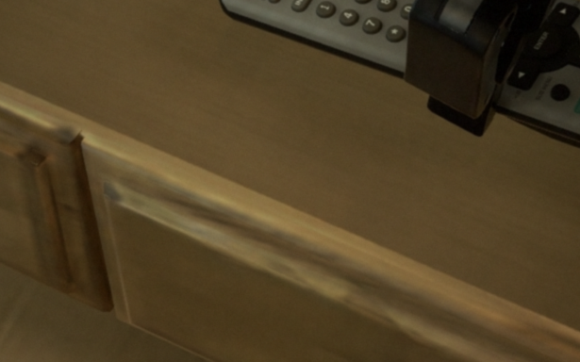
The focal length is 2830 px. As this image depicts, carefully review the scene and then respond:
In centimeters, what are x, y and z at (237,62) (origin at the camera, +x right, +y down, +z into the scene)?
(-2.1, -4.8, 114.6)

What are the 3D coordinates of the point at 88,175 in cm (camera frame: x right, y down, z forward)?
(-7.3, -0.2, 101.7)

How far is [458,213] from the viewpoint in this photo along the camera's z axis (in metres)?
1.088

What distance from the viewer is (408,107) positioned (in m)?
1.122

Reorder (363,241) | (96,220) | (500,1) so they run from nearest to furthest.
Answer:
(500,1)
(363,241)
(96,220)

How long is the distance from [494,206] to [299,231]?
0.138 m

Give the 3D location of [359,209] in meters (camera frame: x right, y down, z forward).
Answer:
(0.027, 0.011, 1.093)

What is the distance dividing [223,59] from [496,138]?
0.390ft

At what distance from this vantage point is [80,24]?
3.828 ft

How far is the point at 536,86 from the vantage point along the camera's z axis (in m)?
0.942

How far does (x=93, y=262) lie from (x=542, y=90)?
212 millimetres

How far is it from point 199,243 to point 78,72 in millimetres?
178

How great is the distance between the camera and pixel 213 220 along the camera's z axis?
98.9 cm

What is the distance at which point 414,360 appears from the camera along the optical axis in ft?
3.188

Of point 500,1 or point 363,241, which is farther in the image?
point 363,241

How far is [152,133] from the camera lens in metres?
1.127

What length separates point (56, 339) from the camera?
52.40 inches

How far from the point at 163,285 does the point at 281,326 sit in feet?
0.172

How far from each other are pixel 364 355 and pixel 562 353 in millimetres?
86

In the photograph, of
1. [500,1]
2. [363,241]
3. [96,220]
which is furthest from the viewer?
[96,220]

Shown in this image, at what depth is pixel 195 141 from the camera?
3.681 ft
